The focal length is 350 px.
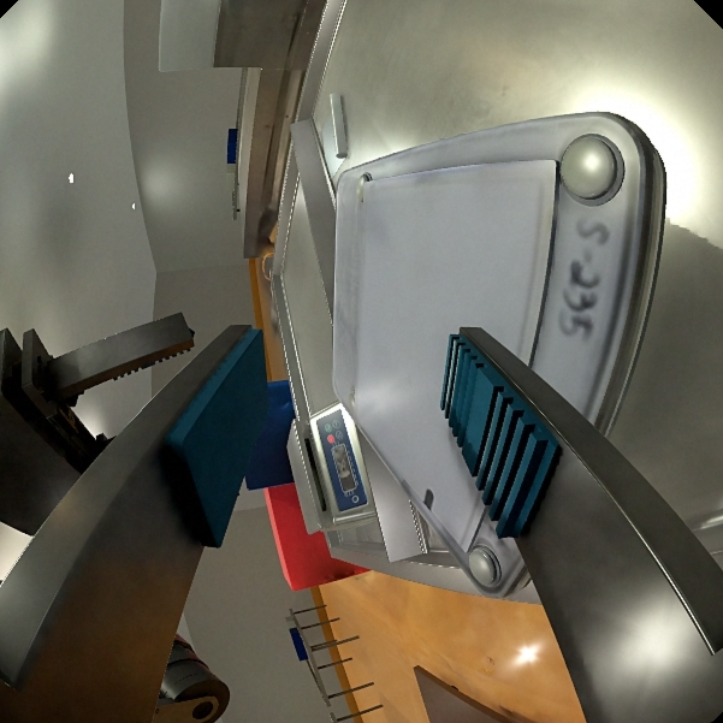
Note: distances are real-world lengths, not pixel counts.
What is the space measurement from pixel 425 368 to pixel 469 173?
0.110m

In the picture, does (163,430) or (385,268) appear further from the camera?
(385,268)

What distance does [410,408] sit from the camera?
219 mm

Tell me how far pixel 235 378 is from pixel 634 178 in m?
0.124

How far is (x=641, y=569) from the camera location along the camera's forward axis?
2.1cm

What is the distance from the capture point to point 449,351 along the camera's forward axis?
0.081 metres

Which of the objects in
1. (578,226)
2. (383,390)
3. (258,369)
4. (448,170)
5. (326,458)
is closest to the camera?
(258,369)

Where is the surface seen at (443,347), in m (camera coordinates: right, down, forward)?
(0.043, -0.008, 0.180)

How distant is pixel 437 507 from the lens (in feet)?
0.655

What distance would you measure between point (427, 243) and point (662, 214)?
12.2 cm

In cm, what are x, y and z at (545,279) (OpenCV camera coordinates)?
(6.9, -3.1, 11.5)

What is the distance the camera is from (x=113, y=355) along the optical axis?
0.138m

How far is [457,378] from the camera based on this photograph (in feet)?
0.245

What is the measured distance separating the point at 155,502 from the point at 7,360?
0.498 feet

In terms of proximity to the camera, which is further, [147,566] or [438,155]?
[438,155]

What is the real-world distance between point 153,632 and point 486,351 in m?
0.072

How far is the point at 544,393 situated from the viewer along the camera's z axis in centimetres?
5.0

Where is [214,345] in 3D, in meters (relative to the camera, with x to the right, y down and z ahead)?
(-0.030, -0.003, 0.066)

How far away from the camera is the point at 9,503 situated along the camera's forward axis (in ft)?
0.378

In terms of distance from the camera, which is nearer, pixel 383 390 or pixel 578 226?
pixel 578 226

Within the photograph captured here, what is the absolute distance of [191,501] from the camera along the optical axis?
41mm

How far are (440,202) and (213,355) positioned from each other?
0.147 meters

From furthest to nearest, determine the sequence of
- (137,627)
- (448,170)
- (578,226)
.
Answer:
(448,170) > (578,226) > (137,627)
